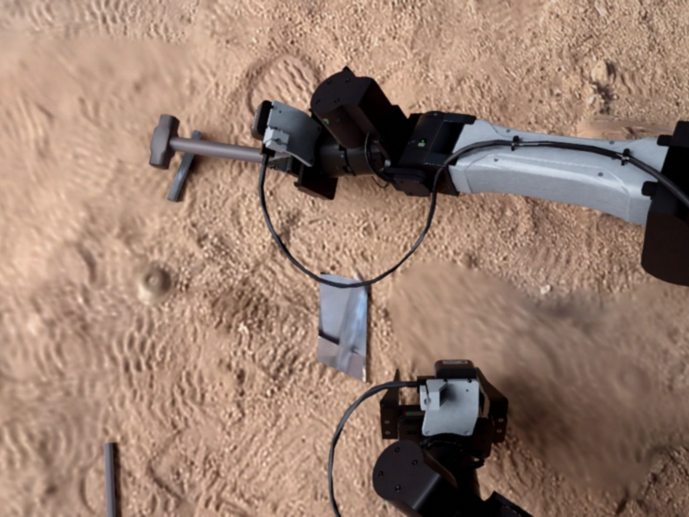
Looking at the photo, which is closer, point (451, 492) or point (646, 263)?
point (451, 492)

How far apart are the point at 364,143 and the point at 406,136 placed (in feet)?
0.16

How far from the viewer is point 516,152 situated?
0.50 metres

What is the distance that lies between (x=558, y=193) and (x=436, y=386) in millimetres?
218

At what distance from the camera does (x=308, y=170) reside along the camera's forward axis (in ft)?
2.12

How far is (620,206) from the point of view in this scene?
46.3 cm

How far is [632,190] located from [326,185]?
1.153 ft

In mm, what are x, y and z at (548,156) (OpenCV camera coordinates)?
(184, -92, 483)

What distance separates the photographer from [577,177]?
0.47 m

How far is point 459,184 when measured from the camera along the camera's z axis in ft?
1.79

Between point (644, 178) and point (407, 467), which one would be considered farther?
point (407, 467)

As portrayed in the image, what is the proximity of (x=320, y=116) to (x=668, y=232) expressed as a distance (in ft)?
1.09

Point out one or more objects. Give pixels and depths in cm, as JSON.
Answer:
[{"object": "dark grey hammer", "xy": [168, 126], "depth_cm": 74.7}, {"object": "grey metal rod", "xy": [109, 462], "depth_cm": 66.0}]

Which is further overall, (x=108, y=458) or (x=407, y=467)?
(x=108, y=458)

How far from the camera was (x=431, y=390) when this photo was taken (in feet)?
1.73

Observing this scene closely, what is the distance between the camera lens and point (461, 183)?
1.775 feet

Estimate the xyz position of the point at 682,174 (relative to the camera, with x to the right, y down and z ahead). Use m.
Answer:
(0.307, -0.076, 0.489)

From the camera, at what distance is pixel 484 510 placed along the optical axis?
486mm
